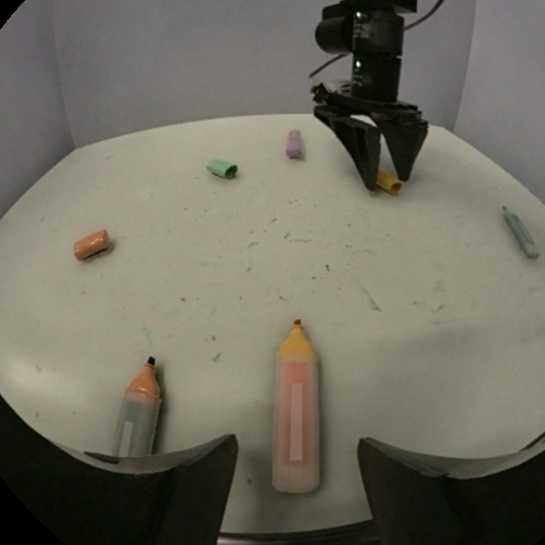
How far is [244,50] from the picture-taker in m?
0.447

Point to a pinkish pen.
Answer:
(300, 383)

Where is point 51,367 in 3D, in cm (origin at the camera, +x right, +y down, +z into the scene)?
(-18.0, 7.9, 14.6)

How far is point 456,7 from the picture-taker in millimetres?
275

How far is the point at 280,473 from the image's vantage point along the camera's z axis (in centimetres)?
9.8

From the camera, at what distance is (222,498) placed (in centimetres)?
7.5

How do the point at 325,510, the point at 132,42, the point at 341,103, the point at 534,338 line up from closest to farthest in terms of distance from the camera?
the point at 325,510 → the point at 534,338 → the point at 341,103 → the point at 132,42

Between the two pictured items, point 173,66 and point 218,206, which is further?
point 173,66

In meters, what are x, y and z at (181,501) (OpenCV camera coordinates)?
(-0.026, 0.061, 0.047)

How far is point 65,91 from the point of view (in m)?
0.447

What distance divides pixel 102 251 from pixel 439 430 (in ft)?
1.058

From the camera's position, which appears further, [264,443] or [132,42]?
[132,42]

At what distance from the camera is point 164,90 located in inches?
19.97

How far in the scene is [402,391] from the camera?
5.21 inches

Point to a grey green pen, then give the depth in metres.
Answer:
(529, 244), 0.188 metres

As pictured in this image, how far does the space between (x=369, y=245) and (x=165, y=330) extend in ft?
0.602

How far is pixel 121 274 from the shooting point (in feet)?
0.695

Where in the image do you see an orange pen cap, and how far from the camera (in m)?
(80, 248), 0.215 m

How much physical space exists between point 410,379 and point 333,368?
5.1cm

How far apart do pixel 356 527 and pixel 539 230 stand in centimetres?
41.8
